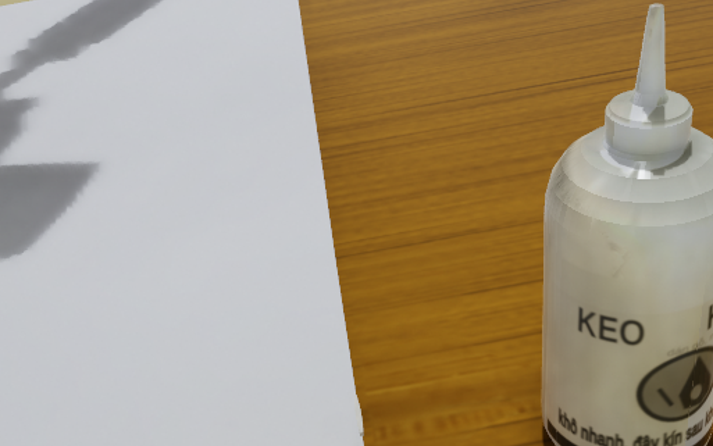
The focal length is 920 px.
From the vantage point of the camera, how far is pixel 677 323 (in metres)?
0.245

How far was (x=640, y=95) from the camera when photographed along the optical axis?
0.238m

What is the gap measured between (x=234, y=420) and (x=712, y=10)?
428 millimetres

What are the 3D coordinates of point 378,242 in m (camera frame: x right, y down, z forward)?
(0.010, 0.009, 0.408)

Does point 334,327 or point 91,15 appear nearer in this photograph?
point 334,327

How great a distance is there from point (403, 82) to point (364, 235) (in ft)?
0.542

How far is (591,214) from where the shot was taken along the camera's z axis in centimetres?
23.9

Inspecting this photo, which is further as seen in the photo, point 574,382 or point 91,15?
point 91,15

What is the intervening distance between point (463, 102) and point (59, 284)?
9.52 inches

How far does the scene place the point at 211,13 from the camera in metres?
0.692

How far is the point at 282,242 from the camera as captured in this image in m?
0.408

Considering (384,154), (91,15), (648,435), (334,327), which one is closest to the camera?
(648,435)

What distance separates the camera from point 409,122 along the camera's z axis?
1.653 feet

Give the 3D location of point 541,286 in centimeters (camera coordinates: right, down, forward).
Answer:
(7.4, 2.5, 36.5)

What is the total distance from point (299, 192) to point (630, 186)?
0.231m

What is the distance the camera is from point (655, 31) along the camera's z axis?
229 mm

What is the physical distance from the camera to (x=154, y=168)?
1.594 feet
